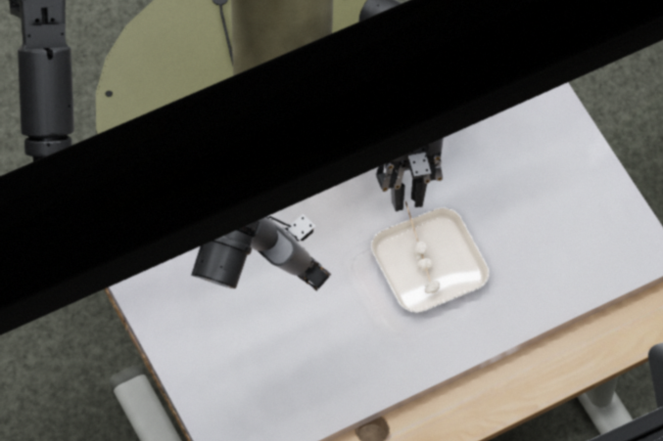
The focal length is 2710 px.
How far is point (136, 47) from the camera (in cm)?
461.2
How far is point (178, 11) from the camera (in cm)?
465.0
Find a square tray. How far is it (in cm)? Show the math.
Location: (448, 244)
Opposite edges: (385, 277), (473, 241)
Size in pixels = sqrt((473 - 385)^2 + (277 - 241)^2) = 95 px
True size ≈ 14.8 cm
Depth = focal length * true size / size in pixels = 2710 * 14.8 / 95 = 422.2 cm
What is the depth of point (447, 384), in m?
4.09
